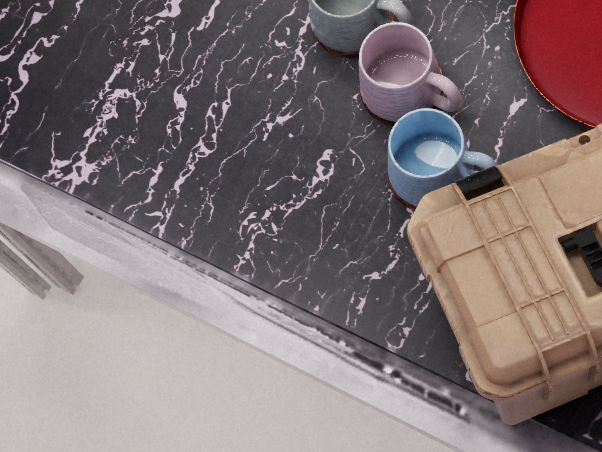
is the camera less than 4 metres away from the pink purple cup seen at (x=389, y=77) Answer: yes
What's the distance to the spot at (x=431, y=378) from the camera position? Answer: About 1.70 metres.
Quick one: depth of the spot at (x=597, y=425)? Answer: The camera is 1.63 metres from the spot at (x=597, y=425).
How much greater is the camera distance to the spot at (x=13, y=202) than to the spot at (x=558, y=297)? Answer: Approximately 0.41 metres.
